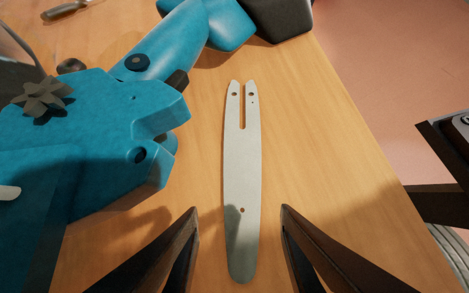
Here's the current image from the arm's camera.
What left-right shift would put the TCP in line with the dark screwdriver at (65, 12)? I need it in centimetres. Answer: 25.4 cm left
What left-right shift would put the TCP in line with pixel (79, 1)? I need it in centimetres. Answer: 23.5 cm left
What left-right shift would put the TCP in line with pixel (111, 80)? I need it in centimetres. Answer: 7.2 cm left
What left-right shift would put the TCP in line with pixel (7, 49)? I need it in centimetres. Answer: 21.8 cm left
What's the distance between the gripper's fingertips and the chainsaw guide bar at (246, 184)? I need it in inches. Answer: 1.8 in
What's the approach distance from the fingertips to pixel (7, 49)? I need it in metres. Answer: 0.093 m
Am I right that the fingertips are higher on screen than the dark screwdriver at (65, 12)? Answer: no
